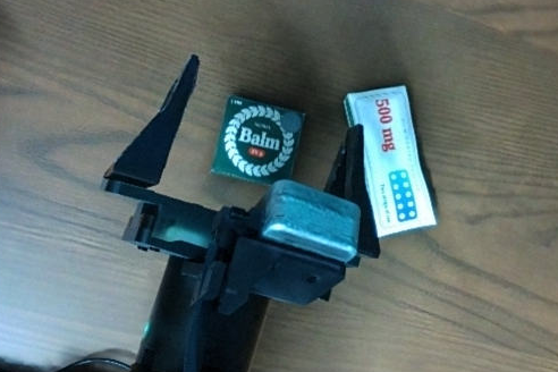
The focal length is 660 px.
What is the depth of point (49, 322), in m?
0.507
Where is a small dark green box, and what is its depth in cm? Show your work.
Pixel: (255, 133)
Opposite edges: (248, 181), (266, 104)
Size in pixels = √((266 - 248)² + (181 - 104)²) = 79 px
Physical size ≈ 6.4 cm
Depth = focal length × physical size / size in pixels = 660 × 6.4 / 79 = 53.5 cm
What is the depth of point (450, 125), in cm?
59.3
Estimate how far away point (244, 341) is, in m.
0.324
